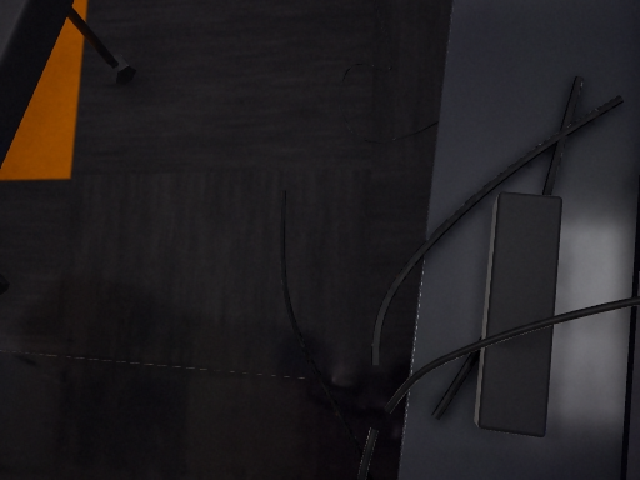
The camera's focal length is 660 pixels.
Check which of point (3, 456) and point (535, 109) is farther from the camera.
point (3, 456)
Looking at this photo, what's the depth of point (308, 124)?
1.276 m
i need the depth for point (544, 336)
0.406 m
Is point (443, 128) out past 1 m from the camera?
no
